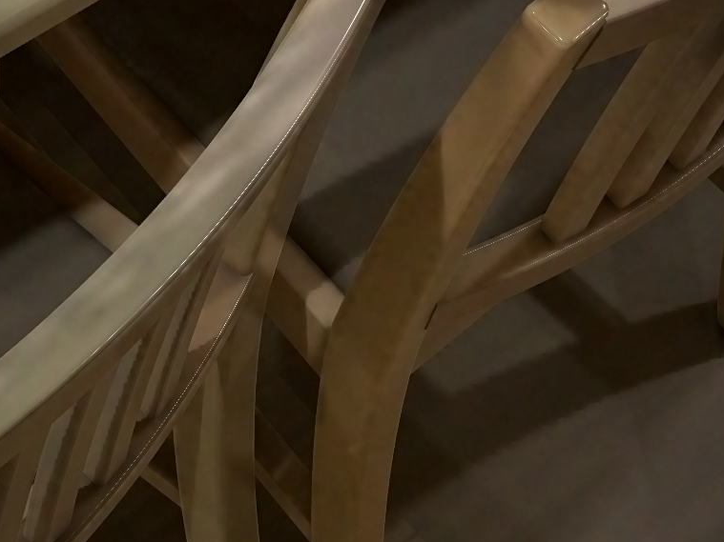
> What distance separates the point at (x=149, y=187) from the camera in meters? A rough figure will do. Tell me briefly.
Somewhere near 2.2 m.
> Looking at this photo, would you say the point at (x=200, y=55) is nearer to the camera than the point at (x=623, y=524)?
Yes.
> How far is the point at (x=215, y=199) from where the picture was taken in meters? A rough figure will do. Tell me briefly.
1.2 m, roughly.
